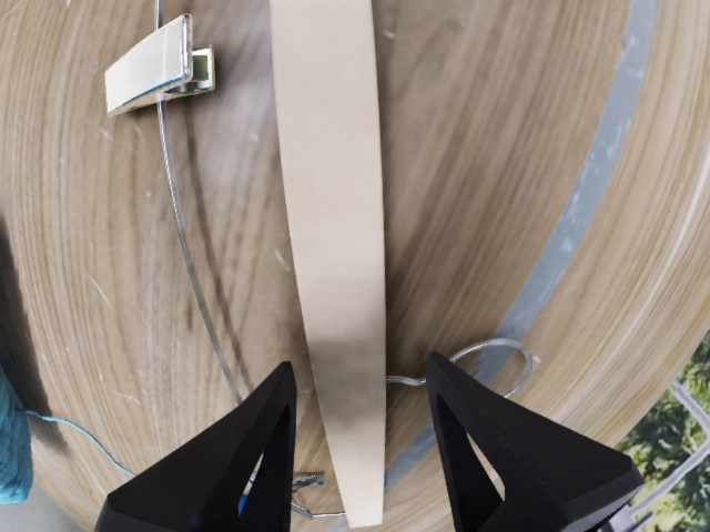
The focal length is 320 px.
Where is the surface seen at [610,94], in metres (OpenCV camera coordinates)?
(0.104, -0.069, 0.086)

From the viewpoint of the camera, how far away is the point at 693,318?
151 millimetres

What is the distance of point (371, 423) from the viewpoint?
0.129 meters

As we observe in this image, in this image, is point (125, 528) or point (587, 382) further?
point (587, 382)

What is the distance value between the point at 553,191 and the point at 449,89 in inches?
2.20

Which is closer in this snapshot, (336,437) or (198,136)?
(198,136)

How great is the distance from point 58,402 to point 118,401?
0.260ft

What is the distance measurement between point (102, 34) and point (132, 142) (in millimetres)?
47

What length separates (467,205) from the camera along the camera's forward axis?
105mm

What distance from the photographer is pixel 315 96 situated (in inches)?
2.90

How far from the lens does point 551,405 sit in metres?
0.163

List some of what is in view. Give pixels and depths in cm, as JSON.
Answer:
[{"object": "hanger", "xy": [324, 32], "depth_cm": 6.6}]

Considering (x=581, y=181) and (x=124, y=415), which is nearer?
(x=581, y=181)

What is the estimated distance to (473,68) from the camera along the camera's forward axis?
0.276 feet

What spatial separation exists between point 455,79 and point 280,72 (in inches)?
2.15

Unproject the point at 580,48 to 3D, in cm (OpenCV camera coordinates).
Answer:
(8.5, -8.2, 7.8)

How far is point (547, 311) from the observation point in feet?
0.421

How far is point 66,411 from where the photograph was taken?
0.490 feet
